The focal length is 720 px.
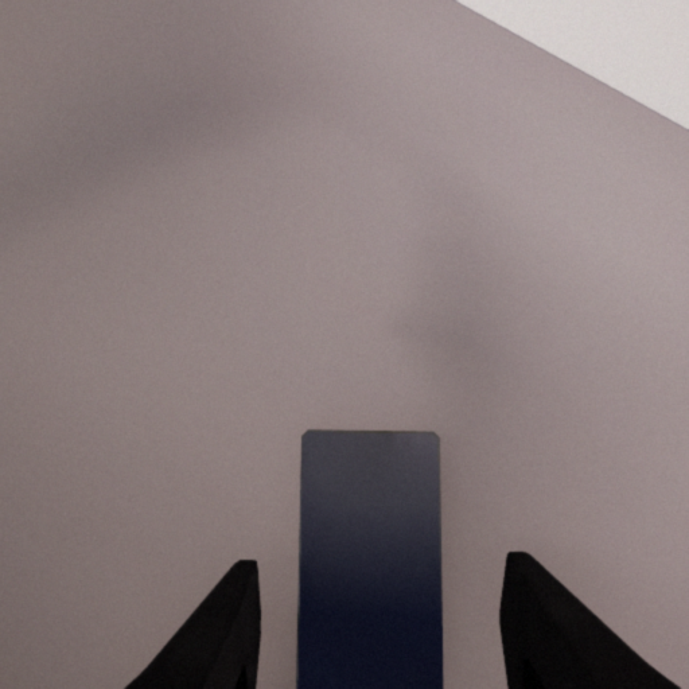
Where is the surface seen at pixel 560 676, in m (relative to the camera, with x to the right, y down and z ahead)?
(0.024, 0.037, 0.082)

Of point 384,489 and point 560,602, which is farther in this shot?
point 384,489

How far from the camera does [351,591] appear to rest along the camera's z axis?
11.4 centimetres

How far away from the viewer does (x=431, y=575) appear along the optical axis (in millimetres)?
113

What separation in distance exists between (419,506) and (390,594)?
14 millimetres

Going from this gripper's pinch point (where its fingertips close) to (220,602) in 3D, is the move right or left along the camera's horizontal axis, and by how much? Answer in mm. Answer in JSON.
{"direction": "left", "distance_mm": 22}

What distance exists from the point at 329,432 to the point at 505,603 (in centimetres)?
3.7

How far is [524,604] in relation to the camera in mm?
97

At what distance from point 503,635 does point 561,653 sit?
30 millimetres

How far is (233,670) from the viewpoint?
90 millimetres

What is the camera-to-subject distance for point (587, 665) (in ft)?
0.245

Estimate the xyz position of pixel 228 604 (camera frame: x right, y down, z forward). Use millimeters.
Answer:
(-15, 34, 94)

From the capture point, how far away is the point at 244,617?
3.82 inches

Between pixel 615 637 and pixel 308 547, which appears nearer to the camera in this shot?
pixel 615 637

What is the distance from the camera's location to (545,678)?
0.286 ft

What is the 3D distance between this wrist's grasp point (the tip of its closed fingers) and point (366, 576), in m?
0.003

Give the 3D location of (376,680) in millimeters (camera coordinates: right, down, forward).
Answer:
(5, 52, 112)

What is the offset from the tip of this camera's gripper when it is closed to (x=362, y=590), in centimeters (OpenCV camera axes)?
(-0.3, 0.1, 0.2)

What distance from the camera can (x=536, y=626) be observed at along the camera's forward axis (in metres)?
0.090

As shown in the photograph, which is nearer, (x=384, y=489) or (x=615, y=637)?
(x=615, y=637)

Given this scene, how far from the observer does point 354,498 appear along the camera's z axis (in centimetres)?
11.5

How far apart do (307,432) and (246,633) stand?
3.1cm
